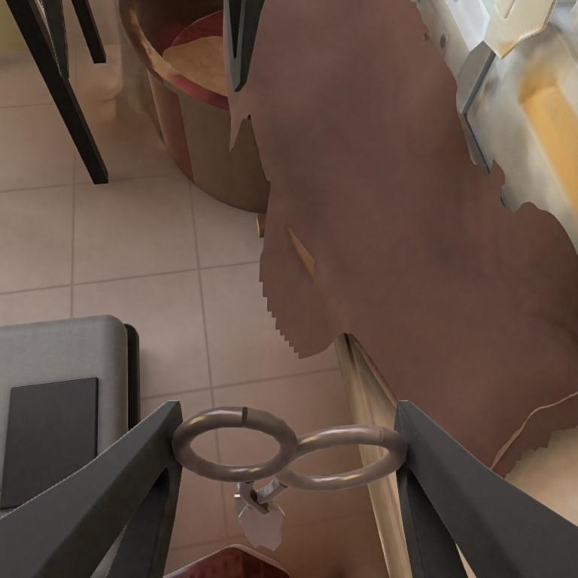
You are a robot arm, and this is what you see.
### which of the metal scissors at (x=260, y=516) and the spot at (x=438, y=302) does the camera see from farther away
The spot at (x=438, y=302)

### Which is further into the scene, the spot at (x=53, y=25) or the spot at (x=134, y=538)?
The spot at (x=53, y=25)

### What's the depth to the spot at (x=192, y=170)? Give it in centimeters.
126.4 centimeters

### Has the spot at (x=560, y=290) got more than 40 centimeters of space between it and the camera?
No

### How far back from the lens is the spot at (x=139, y=561)? Give it in centimeters.
9.3 centimeters

### What's the distance to the spot at (x=214, y=109) from the camera position? Give it in centimeters.
95.6 centimeters

